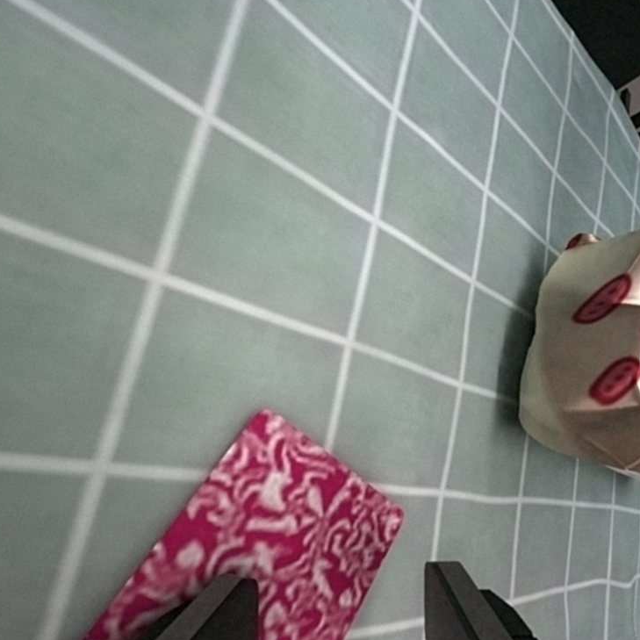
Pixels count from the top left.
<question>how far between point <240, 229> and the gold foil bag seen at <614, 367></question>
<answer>11.7 cm</answer>
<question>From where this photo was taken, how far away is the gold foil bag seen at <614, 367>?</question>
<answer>8.6 cm</answer>
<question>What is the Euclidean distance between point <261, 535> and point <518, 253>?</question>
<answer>14.3 cm</answer>
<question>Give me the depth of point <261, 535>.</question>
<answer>6.1 cm</answer>
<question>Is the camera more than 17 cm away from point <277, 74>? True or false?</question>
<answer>false</answer>
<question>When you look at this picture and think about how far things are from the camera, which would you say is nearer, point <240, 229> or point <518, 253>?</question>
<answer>point <240, 229></answer>
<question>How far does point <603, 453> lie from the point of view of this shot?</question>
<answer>7.7 cm</answer>
